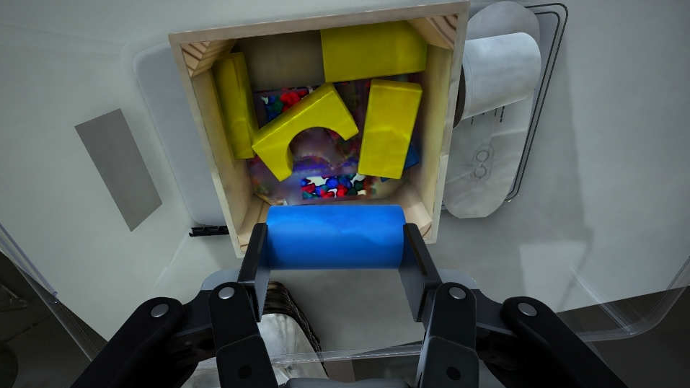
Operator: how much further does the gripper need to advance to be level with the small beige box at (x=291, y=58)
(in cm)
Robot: 10.2 cm forward.
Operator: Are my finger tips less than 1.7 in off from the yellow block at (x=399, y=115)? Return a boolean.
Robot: false
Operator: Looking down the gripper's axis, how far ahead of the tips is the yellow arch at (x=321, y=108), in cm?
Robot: About 6.5 cm, forward only.
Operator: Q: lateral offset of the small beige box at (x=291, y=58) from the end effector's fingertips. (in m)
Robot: Something like 0.025 m left.
